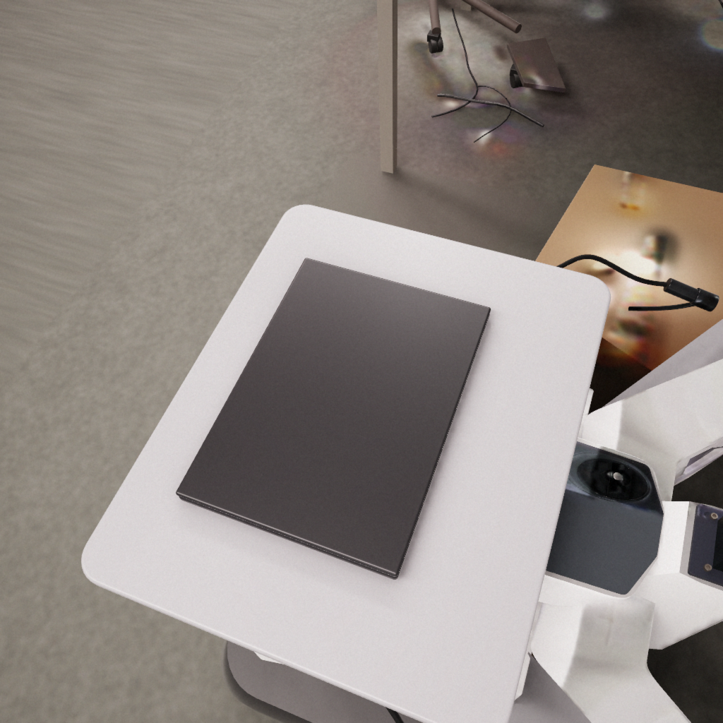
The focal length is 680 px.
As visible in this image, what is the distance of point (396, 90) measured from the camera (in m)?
1.869

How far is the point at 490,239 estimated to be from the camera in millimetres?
1924

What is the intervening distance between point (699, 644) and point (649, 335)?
2.131ft

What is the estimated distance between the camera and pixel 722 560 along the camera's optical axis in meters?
0.656

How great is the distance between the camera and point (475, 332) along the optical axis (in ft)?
2.471

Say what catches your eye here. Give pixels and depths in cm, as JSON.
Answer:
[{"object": "laptop computer", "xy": [299, 406], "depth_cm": 71.2}]

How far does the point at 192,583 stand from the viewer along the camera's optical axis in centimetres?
63.8

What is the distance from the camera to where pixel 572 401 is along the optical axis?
72.4 cm

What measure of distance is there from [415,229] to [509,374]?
1275mm

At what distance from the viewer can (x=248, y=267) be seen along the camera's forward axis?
6.256ft

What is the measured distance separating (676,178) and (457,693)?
6.117ft

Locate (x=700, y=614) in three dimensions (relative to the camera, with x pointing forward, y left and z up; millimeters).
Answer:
(712, -352, -263)

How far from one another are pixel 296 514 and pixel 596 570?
0.313 m

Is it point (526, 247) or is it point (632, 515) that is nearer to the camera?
point (632, 515)

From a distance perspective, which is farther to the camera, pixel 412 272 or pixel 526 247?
pixel 526 247

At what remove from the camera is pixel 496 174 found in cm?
206.2

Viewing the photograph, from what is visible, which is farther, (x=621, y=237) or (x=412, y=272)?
(x=621, y=237)

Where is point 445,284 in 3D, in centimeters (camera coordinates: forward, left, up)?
(81.4, -10.0, 9.1)
